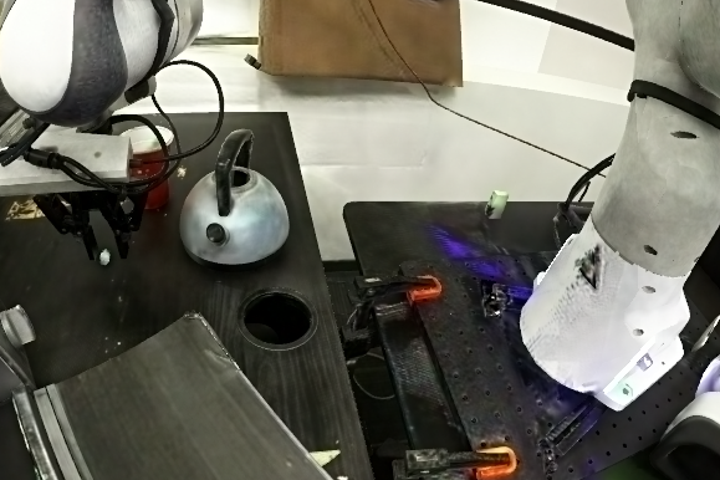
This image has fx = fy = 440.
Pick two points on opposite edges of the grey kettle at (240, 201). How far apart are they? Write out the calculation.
True size ≈ 12.3 cm
Endpoints: (180, 229), (274, 187)
Size in the image = √((274 - 180)² + (229 - 187)²) = 103 px
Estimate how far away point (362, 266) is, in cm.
52.0
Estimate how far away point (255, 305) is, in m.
0.484
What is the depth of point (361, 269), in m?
0.519
